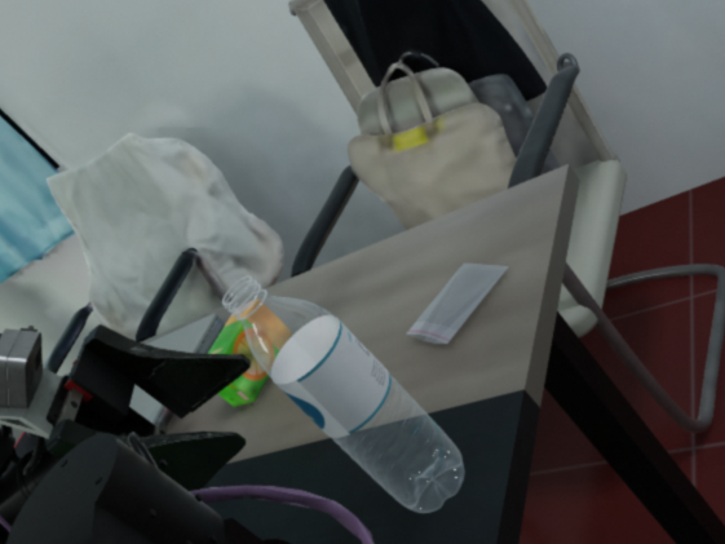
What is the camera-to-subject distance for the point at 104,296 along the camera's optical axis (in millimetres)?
2281

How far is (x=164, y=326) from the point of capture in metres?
2.184

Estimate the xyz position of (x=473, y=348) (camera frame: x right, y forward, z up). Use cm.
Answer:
(9.9, 68.5, -6.8)

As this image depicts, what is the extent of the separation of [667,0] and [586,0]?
6.63 inches

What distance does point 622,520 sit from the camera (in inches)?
54.30

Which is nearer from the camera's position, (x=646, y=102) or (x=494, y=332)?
(x=494, y=332)

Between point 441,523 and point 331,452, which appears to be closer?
point 441,523

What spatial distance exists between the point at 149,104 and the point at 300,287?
1429mm

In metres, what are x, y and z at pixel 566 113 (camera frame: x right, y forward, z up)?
(0.381, 1.429, 0.296)

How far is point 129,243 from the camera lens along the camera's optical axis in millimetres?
2082

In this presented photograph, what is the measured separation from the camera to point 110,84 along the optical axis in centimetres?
225.3

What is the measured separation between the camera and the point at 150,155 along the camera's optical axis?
1889 millimetres

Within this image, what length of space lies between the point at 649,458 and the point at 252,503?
498 millimetres

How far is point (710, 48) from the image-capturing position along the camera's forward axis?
66.29 inches

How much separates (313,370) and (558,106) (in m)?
0.867

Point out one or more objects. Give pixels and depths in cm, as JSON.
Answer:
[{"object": "clear water bottle", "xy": [425, 460], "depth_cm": 54.4}, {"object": "zip bag", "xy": [451, 300], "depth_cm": 75.0}]

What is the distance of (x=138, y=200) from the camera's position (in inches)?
77.70

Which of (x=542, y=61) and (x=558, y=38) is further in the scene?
(x=558, y=38)
